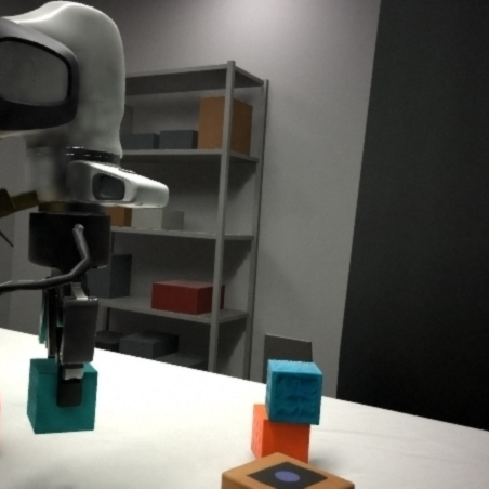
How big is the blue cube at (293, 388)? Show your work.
Actual size ≈ 6.9 cm
Endpoints: (291, 422), (296, 361)
Size in the image = sqrt((296 - 291)^2 + (422 - 361)^2) = 61 px
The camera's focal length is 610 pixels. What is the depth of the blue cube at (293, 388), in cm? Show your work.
Depth = focal length * actual size / size in the image = 610 * 6.9 / 61 = 69.0 cm
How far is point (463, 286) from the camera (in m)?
1.153
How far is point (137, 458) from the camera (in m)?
0.670
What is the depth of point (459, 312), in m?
1.155
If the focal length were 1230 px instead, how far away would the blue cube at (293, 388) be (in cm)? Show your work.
Depth = focal length * actual size / size in the image = 1230 * 6.9 / 61 = 139.1 cm
